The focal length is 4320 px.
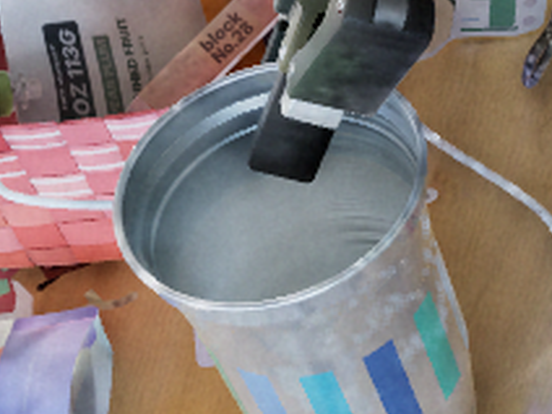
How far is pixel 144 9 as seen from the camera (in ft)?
4.79

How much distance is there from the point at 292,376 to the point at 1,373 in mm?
151

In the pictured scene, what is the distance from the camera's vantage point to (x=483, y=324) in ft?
4.56

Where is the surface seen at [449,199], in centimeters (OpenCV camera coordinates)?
(5.7, -0.3, 142.9)

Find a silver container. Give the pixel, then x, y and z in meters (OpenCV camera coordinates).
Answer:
(347, 303), at (0.021, 0.028, 1.269)

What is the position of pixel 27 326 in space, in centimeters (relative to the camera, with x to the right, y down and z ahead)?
(-8.2, 4.0, 143.1)

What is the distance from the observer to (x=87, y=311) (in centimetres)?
142.4

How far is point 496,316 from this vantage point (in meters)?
1.39

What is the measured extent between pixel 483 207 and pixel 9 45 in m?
0.17

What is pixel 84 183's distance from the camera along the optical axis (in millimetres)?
1410

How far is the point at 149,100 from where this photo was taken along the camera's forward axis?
55.71 inches

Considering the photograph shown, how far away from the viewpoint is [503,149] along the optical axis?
1.44 m

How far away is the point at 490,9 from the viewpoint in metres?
1.48

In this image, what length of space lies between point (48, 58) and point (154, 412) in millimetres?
129
